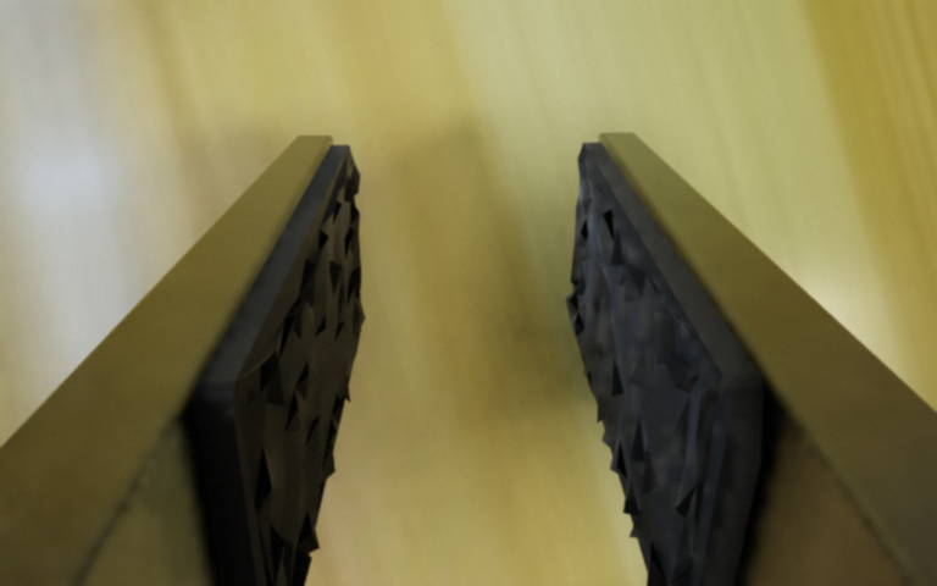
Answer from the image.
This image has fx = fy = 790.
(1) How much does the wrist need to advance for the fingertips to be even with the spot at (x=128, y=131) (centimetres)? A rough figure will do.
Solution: 4 cm
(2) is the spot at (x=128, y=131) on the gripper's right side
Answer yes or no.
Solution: No
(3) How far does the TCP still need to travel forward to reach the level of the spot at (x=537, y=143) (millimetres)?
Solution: 37 mm
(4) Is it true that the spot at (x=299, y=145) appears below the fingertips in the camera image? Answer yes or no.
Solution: No
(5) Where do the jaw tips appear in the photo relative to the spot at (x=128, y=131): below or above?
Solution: Below
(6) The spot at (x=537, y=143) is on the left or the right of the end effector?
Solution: Right
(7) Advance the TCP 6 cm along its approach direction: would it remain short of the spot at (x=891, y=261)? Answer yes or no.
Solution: No
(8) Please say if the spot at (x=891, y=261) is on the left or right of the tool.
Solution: Right
